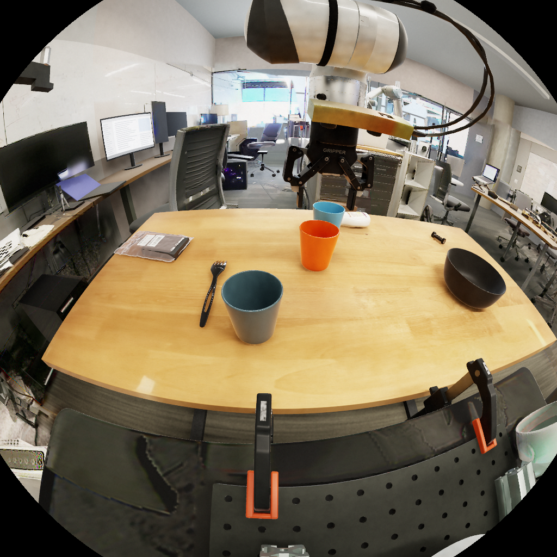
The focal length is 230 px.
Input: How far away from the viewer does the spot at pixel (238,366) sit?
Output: 28.0 centimetres
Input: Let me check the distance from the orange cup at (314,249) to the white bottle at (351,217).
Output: 25.9 centimetres
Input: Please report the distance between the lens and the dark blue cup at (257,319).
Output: 25.8 centimetres
